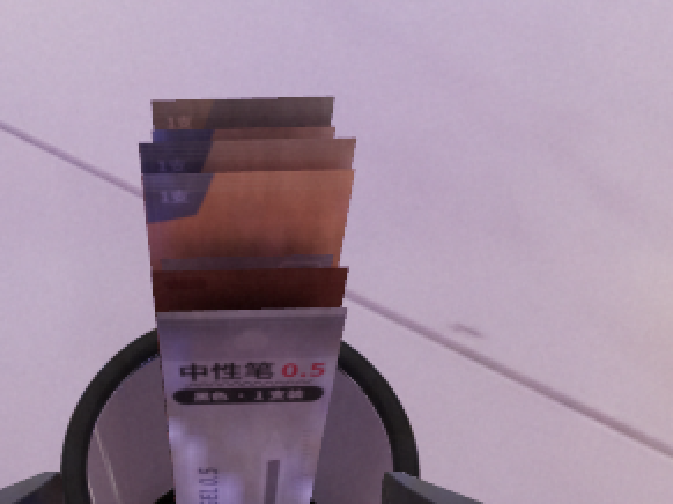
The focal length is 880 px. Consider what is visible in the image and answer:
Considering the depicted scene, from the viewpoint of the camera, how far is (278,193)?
0.15 meters

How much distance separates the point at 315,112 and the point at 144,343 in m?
0.10

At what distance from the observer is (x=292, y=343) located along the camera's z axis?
0.494 feet

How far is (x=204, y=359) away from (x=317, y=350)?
0.02 meters

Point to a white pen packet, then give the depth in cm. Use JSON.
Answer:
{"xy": [267, 414], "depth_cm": 16.9}

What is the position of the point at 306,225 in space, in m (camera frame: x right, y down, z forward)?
(-0.006, -0.005, 0.156)

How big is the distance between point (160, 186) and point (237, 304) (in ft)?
0.08

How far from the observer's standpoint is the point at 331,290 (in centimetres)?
15.3

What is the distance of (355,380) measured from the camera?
0.784 ft

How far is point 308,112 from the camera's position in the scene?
0.531 ft

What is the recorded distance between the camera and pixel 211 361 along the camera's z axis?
0.15m

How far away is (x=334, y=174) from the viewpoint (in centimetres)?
14.8

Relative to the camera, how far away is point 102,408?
225mm

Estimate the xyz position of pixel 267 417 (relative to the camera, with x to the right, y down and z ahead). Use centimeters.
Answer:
(-1.4, 3.2, 17.0)
